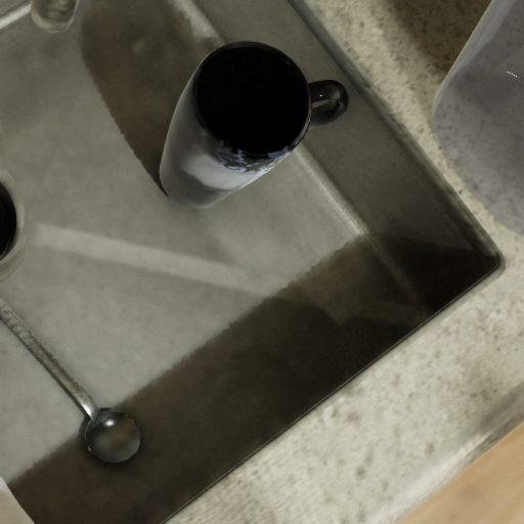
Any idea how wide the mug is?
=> 0.09m
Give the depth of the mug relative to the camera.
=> 1.32m
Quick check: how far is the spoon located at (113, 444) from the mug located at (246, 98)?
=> 0.27m
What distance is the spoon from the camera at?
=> 1.31m
